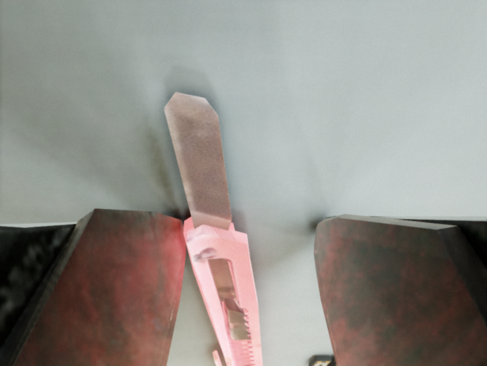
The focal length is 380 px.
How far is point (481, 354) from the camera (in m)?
0.029
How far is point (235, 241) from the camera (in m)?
0.088
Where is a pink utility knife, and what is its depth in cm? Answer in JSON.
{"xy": [208, 221], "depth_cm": 8.6}
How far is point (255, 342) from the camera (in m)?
0.136
